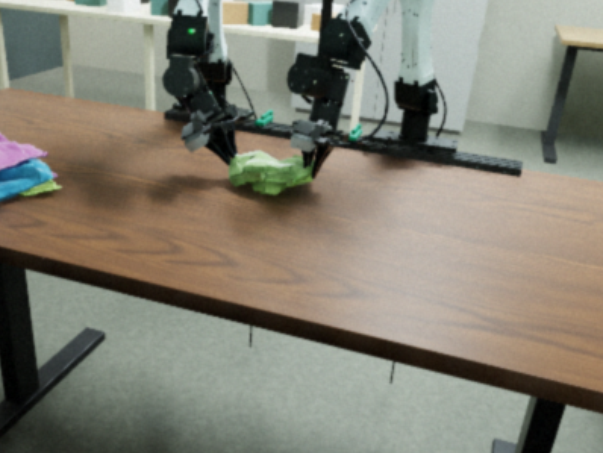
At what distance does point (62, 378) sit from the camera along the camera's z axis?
180.4 cm

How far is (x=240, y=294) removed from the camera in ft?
2.906

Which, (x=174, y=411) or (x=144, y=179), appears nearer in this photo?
(x=144, y=179)

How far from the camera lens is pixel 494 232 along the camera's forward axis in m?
1.142

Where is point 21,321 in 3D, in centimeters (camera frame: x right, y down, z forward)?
(-70.3, 24.0, 159.5)

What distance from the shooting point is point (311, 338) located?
849mm

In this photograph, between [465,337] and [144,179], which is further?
[144,179]

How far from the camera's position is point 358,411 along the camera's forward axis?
179.2cm

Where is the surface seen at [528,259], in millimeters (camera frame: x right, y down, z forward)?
(365, 54, 1053)

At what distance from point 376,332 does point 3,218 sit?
0.642 m

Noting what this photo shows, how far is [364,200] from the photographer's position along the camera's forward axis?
1232 mm

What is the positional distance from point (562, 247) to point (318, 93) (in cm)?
49.6

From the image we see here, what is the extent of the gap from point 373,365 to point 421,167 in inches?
30.96

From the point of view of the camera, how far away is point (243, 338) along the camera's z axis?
6.763 feet

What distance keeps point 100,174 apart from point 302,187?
0.397 metres

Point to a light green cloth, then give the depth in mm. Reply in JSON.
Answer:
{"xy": [288, 170], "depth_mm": 1210}

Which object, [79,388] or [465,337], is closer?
[465,337]

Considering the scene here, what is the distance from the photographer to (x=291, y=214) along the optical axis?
1.148m
